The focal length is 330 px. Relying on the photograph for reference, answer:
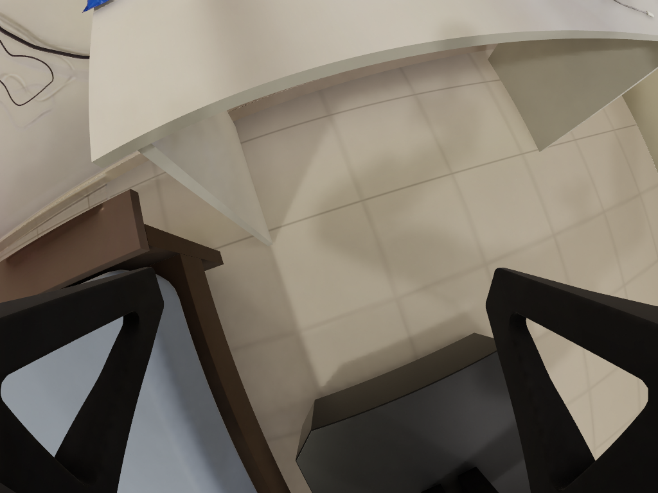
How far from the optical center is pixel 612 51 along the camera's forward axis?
0.517 m

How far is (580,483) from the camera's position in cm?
4.2

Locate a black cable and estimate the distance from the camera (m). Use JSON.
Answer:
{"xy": [18, 40], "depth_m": 0.325}

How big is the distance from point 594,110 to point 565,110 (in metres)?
0.121

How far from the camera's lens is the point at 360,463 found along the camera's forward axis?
62.5cm

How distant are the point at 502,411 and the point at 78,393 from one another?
87.1cm

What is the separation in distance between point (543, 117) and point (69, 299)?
3.979 ft

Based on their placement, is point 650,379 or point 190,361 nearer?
point 650,379

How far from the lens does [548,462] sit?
5.4cm

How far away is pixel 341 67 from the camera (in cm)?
23.0

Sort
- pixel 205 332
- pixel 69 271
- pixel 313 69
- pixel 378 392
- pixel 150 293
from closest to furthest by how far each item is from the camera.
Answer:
pixel 150 293 < pixel 313 69 < pixel 69 271 < pixel 205 332 < pixel 378 392

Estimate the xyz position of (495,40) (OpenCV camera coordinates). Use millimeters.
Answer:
(150, -187, 237)

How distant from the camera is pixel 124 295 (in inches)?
2.86

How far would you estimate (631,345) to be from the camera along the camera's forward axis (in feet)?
0.124

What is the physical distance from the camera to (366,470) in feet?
2.043

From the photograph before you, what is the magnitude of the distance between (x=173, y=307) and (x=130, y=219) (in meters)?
0.178

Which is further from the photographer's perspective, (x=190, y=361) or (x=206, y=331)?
(x=206, y=331)

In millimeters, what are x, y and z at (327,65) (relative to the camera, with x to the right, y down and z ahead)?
(-1, -133, 222)
